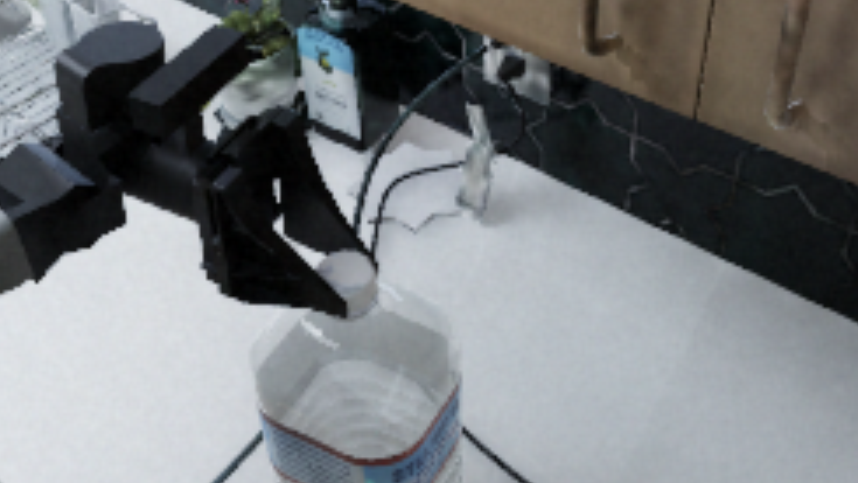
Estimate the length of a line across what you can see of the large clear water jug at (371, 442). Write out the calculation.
Physical size: about 14.3 cm
Endpoints: (266, 446), (461, 440)
Size in pixels = sqrt((461 - 266)^2 + (446 - 440)^2) = 195 px
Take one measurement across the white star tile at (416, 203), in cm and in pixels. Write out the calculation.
Physical size: about 8.9 cm
Endpoints: (382, 212), (458, 193)
Size in pixels = sqrt((458 - 382)^2 + (212 - 193)^2) = 78 px
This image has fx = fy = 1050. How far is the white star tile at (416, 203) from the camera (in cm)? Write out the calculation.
Depth = focal length * physical size / size in pixels = 1050 * 8.9 / 78 = 119.8 cm
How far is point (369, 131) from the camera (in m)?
1.235
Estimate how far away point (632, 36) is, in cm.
57.7
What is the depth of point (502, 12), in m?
0.640
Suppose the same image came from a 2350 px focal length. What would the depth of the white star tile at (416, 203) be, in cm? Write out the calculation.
Depth = focal length * physical size / size in pixels = 2350 * 8.9 / 78 = 268.1 cm
